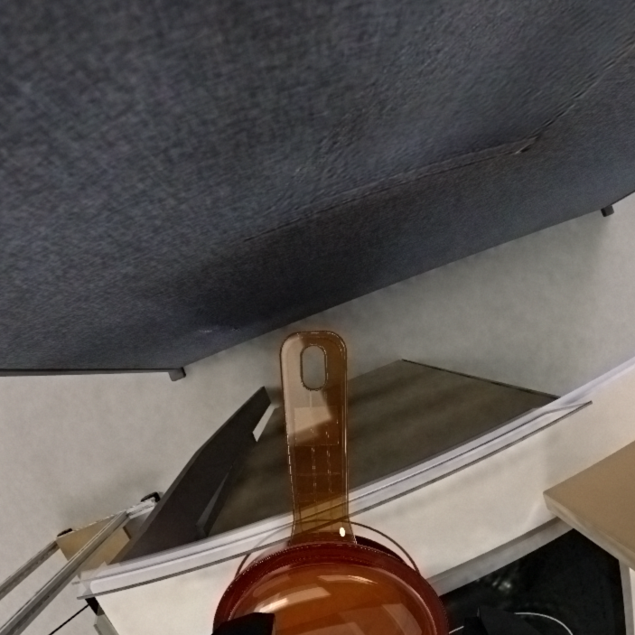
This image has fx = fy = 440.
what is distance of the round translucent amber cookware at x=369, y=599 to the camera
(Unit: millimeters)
116 millimeters.
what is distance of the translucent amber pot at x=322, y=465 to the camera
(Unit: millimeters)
136 millimeters.
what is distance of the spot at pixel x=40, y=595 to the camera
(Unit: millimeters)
421 millimeters.
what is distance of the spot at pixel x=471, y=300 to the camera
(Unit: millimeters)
845 millimeters.
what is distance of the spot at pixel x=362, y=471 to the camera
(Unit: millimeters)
296 millimeters.
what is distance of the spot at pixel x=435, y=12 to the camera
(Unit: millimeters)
122 millimeters.
